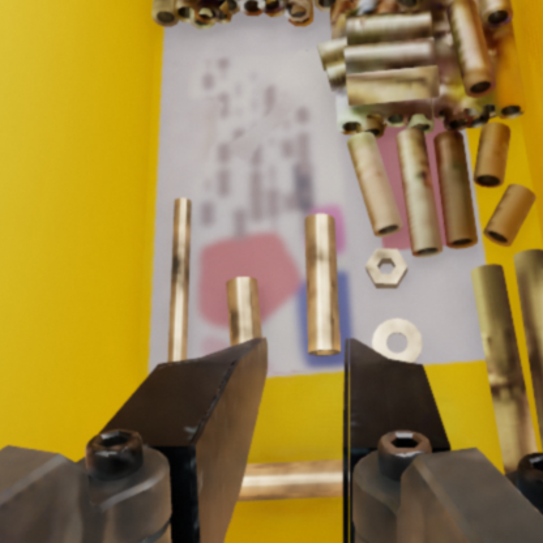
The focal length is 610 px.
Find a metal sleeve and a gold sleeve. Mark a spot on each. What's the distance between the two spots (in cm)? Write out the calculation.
Metal sleeve: pixel (410, 171), depth ≈ 16.7 cm
Gold sleeve: pixel (323, 330), depth ≈ 15.4 cm
Offset across the image ≈ 4.8 cm
Depth offset = 16.7 - 15.4 = 1.3 cm
Distance = √(offset across the image² + depth offset²) = √(4.8² + 1.3²) = 5.0 cm
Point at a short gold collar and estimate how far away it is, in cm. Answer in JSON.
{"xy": [239, 291], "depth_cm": 16.0}
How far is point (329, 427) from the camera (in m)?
0.15
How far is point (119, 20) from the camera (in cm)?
17.5
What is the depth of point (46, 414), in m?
0.12
